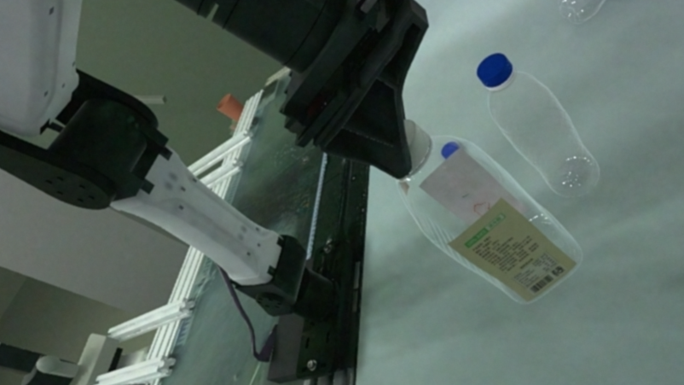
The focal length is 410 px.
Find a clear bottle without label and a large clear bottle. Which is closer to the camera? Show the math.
Clear bottle without label: at (536, 125), depth ≈ 39.4 cm
Large clear bottle: at (519, 230), depth ≈ 32.8 cm
Comparison: 32.8 < 39.4
Closer: large clear bottle
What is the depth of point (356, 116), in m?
0.26
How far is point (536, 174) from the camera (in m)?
0.54
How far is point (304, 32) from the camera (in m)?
0.22
